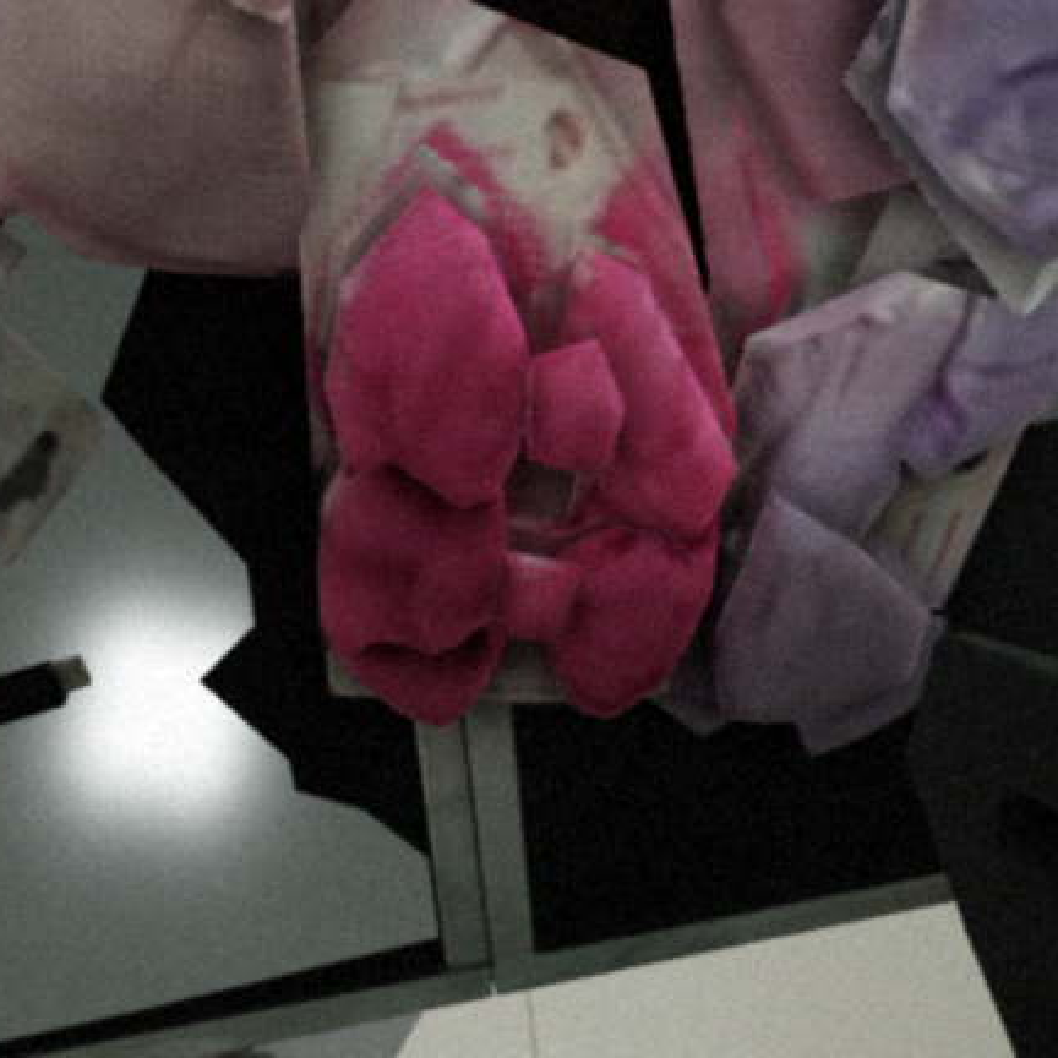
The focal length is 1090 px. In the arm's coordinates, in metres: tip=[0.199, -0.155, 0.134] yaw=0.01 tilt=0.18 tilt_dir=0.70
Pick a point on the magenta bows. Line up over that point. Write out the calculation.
Magenta bows: at (476, 500)
Where the gripper would land: (351, 451)
Gap right in the image ~ 0.020 m
Gap up in the image ~ -0.008 m
Image right, in the arm's axes = (cos(yaw), sin(yaw)) = (cos(0.01), sin(0.01)) = (1.000, 0.010)
Image up, in the arm's axes = (-sin(yaw), cos(yaw)) = (-0.010, 1.000)
Move = gap right * image right + gap up * image up = 0.020 * (1.000, 0.010) + (-0.008) * (-0.010, 1.000) = (0.020, -0.008) m
Target = tip + move = (0.199, -0.155) + (0.020, -0.008) = (0.219, -0.163) m
Distance to move = sqrt(0.020**2 + (-0.008)**2) = 0.022 m
Lined up before the move (within 0.02 m)? 0.022 >= 0.02, so no
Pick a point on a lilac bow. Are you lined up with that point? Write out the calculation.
Lilac bow: at (966, 82)
Where the gripper would land: (351, 451)
Gap right in the image ~ 0.087 m
Gap up in the image ~ 0.055 m
Image right, in the arm's axes = (cos(yaw), sin(yaw)) = (cos(0.01), sin(0.01)) = (1.000, 0.010)
Image up, in the arm's axes = (-sin(yaw), cos(yaw)) = (-0.010, 1.000)
Move = gap right * image right + gap up * image up = 0.087 * (1.000, 0.010) + 0.055 * (-0.010, 1.000) = (0.086, 0.056) m
Target = tip + move = (0.199, -0.155) + (0.086, 0.056) = (0.285, -0.099) m
Distance to move = sqrt(0.086**2 + 0.056**2) = 0.103 m
Lined up (within 0.02 m)? 0.103 >= 0.02, so no
